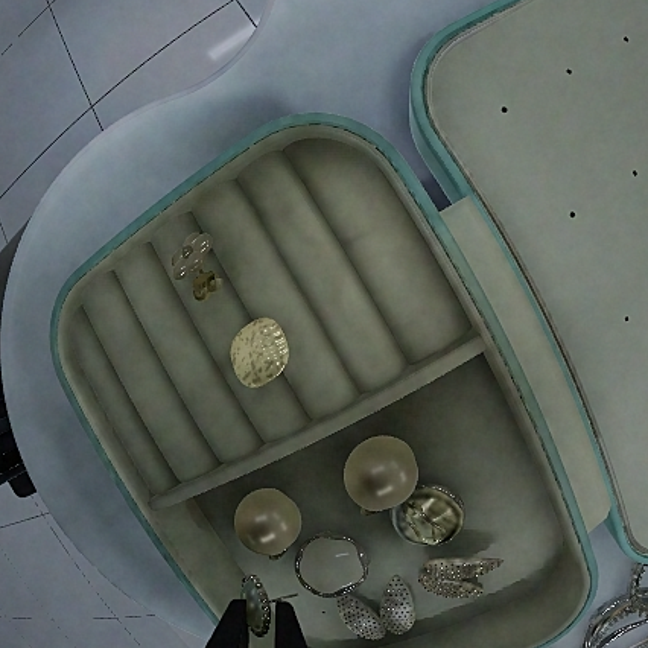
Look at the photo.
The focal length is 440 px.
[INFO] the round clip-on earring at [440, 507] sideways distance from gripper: right: 48 mm
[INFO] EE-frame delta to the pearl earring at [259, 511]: left: 1 mm, then up: 8 mm, then forward: 28 mm
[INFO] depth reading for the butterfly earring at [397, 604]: 111 mm
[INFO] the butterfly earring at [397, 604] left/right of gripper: right
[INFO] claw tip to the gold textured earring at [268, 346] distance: 63 mm
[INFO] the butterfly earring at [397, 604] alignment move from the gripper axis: right: 40 mm, then down: 28 mm
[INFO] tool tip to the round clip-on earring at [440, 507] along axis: 25 mm
